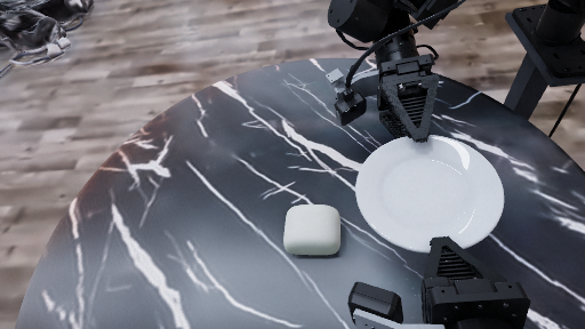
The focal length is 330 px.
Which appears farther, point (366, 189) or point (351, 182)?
point (351, 182)

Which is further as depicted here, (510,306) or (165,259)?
(165,259)

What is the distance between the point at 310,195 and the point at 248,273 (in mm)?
143

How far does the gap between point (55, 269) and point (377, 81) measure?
0.55 metres

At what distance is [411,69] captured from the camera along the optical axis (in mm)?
401

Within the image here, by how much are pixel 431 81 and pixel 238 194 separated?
1.049ft

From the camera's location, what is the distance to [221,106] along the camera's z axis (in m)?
0.66

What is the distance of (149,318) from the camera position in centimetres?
43.3

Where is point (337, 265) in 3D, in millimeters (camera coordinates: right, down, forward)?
(59, 132, 430)

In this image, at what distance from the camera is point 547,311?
14.21 inches

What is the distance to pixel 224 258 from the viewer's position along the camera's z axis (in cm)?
46.4

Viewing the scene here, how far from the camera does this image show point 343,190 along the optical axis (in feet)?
1.62

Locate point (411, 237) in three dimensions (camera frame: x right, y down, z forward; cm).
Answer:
(12.6, 7.6, 34.7)

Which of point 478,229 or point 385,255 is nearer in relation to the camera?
point 478,229

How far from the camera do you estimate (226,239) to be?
481mm

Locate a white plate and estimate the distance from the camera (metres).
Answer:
(423,197), 0.378 metres

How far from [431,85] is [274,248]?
293mm

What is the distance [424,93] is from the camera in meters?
0.41
